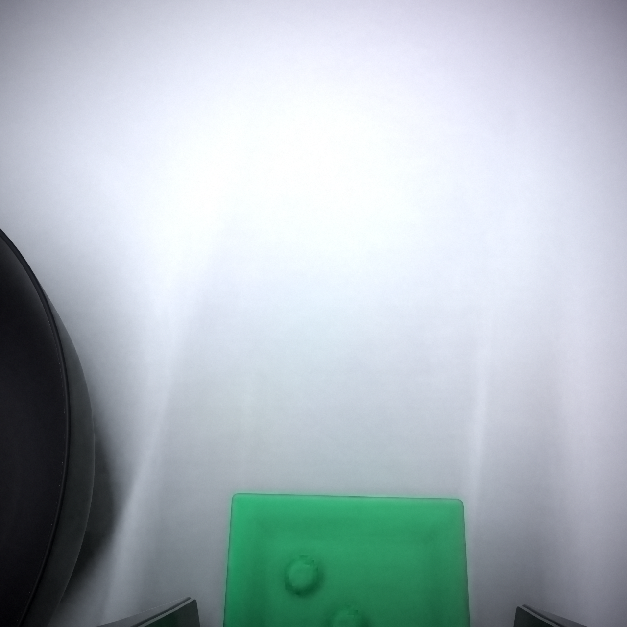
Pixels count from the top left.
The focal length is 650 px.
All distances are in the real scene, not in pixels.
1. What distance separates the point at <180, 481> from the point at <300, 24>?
18.7 cm.
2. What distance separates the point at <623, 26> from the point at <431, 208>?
11.2 cm.
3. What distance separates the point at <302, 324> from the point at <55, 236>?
10.0 cm.
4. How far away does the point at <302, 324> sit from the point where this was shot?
22.4 cm.
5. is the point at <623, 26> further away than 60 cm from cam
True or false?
False.
